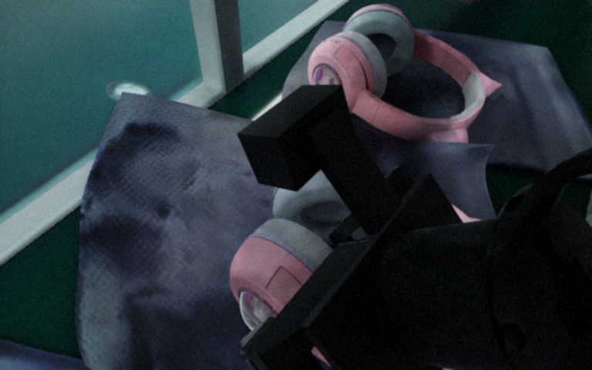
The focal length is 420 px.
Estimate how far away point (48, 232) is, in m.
0.387
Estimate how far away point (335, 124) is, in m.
0.161
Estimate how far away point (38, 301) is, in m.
0.341
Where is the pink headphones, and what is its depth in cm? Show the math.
Pixel: (357, 61)
Edge pixels: (335, 34), (468, 126)
Apparent size = √((468 - 335)² + (126 - 34)²) = 162 px
Real size ≈ 17.4 cm
Depth = focal length × real size / apparent size = 420 × 17.4 / 162 = 45.1 cm
